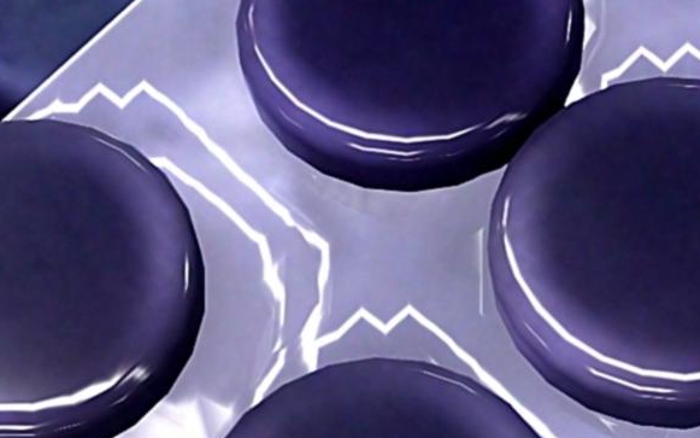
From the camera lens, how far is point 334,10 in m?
0.34

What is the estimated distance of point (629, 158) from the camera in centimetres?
32.5

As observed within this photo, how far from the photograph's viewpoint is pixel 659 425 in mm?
318

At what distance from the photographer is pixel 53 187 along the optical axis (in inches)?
12.98

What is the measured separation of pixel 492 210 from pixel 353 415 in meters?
0.03

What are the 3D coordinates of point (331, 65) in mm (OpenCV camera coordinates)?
(-2, -20, 334)

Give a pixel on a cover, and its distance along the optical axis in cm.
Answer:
[425, 70], 33.3 cm

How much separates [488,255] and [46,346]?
5.8cm

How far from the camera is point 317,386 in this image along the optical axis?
1.035 ft

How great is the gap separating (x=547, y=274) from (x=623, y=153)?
20 mm

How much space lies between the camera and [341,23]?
337 mm

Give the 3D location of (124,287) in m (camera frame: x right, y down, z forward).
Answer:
(-0.029, 0.009, 0.323)

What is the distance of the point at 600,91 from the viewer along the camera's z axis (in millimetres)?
331

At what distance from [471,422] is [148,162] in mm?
57

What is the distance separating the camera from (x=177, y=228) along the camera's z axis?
327 millimetres
